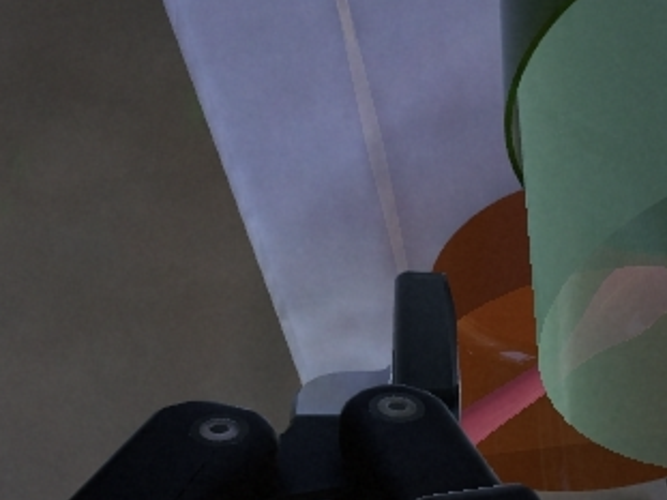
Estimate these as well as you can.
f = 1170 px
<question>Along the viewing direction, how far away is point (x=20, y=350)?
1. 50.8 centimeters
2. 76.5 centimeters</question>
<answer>2</answer>
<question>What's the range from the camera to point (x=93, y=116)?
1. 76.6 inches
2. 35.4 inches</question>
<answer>2</answer>
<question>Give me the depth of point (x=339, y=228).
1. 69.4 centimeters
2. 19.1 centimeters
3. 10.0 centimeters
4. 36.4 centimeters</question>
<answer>4</answer>
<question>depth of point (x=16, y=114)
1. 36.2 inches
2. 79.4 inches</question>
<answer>1</answer>
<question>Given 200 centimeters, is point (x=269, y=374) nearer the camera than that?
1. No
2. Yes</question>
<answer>2</answer>
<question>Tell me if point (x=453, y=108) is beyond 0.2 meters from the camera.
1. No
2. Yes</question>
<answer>2</answer>
